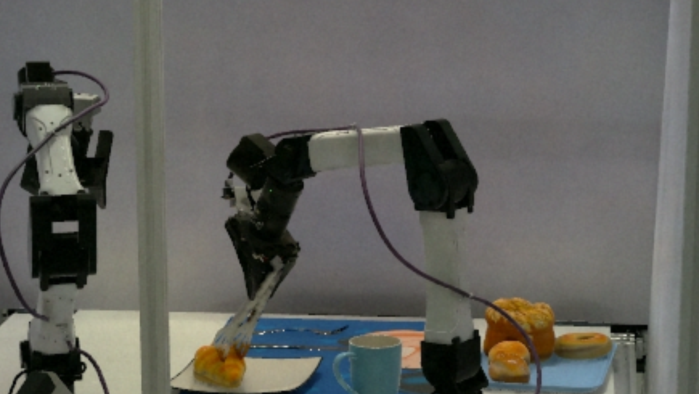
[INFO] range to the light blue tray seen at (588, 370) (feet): 11.6
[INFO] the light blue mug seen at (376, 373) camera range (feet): 10.8
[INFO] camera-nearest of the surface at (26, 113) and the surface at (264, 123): surface at (26, 113)
